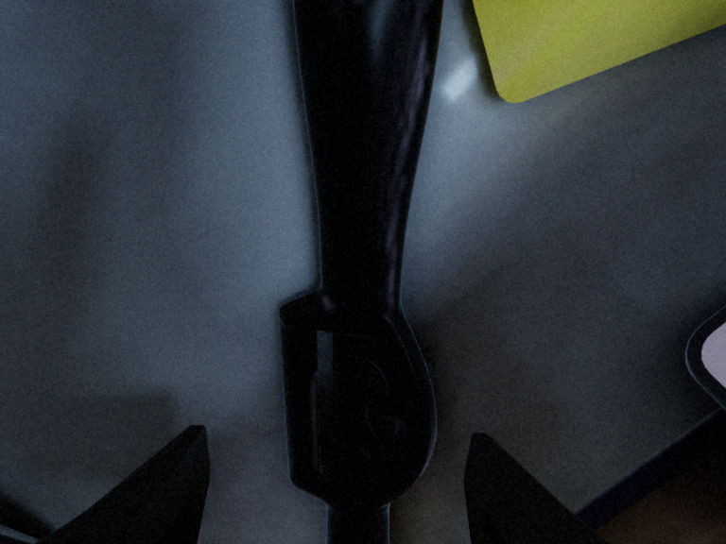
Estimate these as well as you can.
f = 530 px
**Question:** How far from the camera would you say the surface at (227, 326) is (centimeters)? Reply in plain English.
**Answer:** Somewhere near 12.2 centimeters.

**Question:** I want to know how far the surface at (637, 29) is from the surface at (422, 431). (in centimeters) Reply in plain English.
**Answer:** 8.8 centimeters

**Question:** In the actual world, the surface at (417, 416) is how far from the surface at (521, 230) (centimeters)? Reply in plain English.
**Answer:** It comes to 4.6 centimeters.

